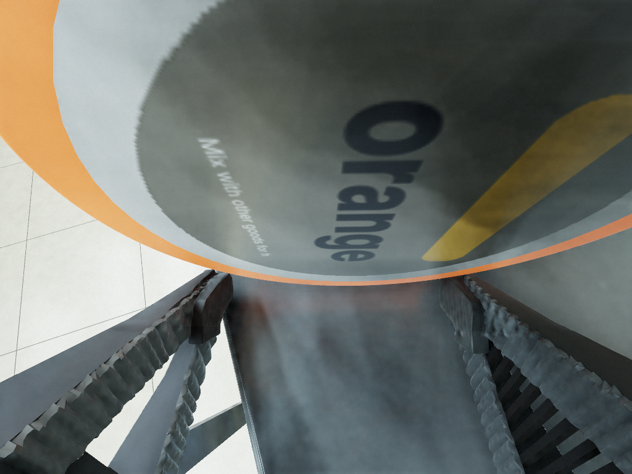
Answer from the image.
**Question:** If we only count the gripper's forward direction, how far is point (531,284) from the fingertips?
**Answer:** About 0.3 inches

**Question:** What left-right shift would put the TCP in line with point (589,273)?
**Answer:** 4.1 inches right

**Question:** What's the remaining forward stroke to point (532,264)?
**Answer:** About 0.6 inches

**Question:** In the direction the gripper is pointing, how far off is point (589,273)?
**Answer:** About 0.5 inches

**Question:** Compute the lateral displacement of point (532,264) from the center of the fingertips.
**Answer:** 3.3 inches right

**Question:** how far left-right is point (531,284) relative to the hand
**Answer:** 3.2 inches right

